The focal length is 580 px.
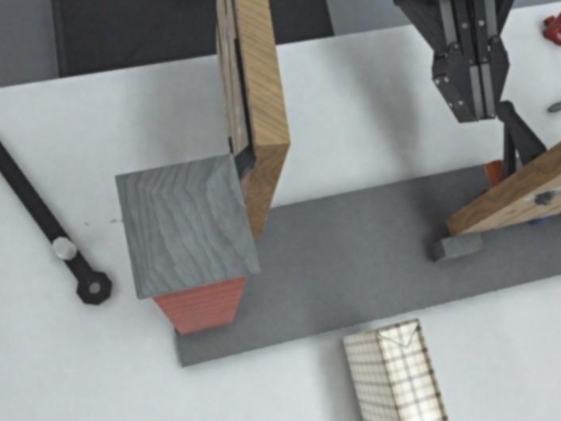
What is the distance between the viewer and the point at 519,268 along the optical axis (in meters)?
0.48

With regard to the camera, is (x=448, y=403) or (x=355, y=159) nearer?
(x=448, y=403)

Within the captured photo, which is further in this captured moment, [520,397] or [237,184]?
[520,397]

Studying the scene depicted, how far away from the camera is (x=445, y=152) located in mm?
519

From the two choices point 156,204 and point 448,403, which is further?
point 448,403

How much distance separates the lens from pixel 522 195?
14.12 inches

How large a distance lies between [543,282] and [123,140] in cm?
37.8

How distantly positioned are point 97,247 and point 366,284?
0.716 feet

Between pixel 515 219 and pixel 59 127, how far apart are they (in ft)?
1.25

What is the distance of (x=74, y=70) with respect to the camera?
43.78 inches

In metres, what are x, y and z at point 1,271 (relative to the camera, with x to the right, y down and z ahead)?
(-0.218, 0.048, 0.448)

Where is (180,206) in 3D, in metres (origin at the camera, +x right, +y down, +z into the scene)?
(-0.036, -0.001, 0.208)

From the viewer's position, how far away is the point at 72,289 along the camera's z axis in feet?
1.48

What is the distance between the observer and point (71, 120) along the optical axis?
1.604ft

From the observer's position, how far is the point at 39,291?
0.45 m

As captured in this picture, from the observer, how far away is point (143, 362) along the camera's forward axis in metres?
0.44

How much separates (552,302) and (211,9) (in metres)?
0.93
